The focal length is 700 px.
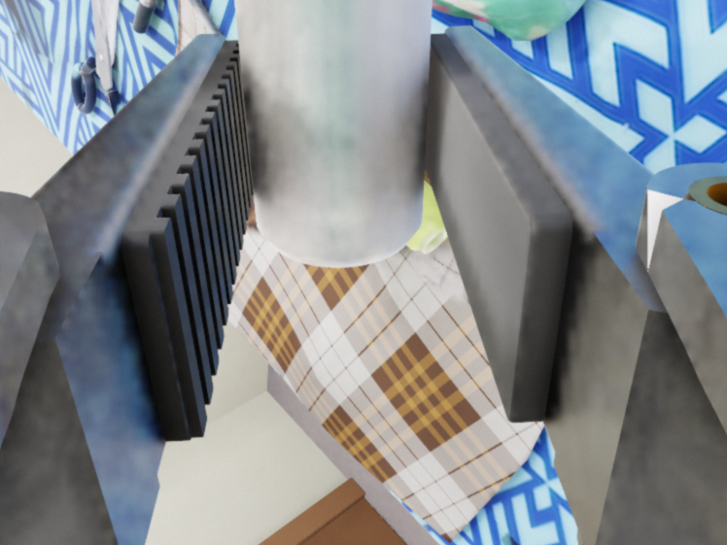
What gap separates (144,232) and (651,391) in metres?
0.035

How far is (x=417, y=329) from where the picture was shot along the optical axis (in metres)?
0.337

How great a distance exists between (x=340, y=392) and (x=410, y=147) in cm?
32.0

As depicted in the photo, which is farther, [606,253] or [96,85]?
[96,85]

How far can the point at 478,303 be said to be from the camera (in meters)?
0.072

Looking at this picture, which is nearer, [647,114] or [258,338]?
[647,114]

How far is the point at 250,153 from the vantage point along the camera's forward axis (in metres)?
0.099

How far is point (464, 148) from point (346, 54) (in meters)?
0.019

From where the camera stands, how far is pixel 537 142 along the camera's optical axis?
6.2 centimetres

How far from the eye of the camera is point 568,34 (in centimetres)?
23.0

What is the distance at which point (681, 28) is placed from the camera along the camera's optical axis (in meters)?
0.203

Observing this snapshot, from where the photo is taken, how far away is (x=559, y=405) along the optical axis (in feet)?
0.183

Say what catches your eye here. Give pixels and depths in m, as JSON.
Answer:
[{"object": "scissors", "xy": [82, 69], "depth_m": 0.523}, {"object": "off-white thread spool", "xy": [367, 113], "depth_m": 0.088}]

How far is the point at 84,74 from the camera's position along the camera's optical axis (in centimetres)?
52.6

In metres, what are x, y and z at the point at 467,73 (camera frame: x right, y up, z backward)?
(0.013, 0.024, -0.084)

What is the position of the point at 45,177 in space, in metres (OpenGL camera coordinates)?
(-0.629, 0.188, -1.377)

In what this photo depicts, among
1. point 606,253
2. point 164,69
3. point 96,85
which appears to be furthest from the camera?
point 96,85

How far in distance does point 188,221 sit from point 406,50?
0.136 feet
